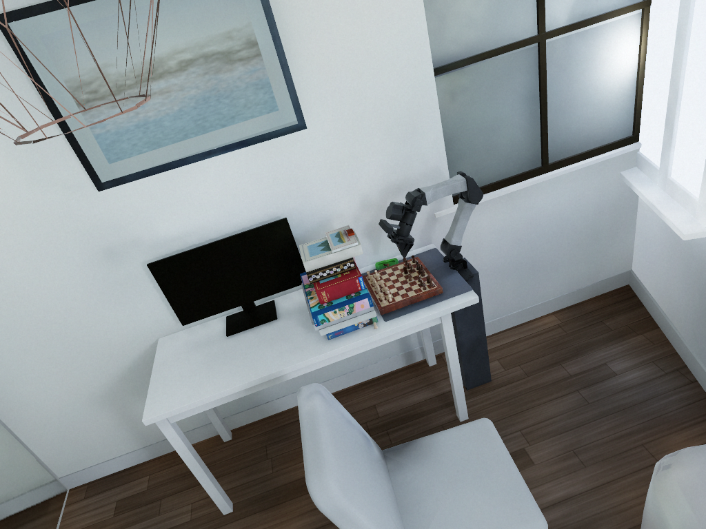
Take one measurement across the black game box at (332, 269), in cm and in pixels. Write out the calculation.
Actual span ≈ 19.2 cm
Opposite edges: (308, 278), (354, 262)
Span in the image = sqrt((354 - 308)^2 + (278 - 262)^2) = 49 px
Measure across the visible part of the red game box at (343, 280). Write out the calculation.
Actual span ≈ 19.1 cm
Opposite edges: (315, 290), (361, 274)
Span in the image = sqrt((361 - 315)^2 + (290 - 274)^2) = 49 px
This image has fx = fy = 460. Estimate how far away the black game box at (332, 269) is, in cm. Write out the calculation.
Distance from the camera = focal length * actual span / span in the image = 460 * 19.2 / 49 = 180.2 cm
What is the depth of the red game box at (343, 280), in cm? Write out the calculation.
Distance from the camera = focal length * actual span / span in the image = 460 * 19.1 / 49 = 179.3 cm
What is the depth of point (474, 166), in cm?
218.2
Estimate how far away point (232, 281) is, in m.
2.058
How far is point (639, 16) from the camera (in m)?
2.018
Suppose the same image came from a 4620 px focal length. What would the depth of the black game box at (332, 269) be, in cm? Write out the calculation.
Distance from the camera = focal length * actual span / span in the image = 4620 * 19.2 / 49 = 1810.3 cm
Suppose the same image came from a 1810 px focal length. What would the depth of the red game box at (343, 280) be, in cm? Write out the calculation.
Distance from the camera = focal length * actual span / span in the image = 1810 * 19.1 / 49 = 705.5 cm
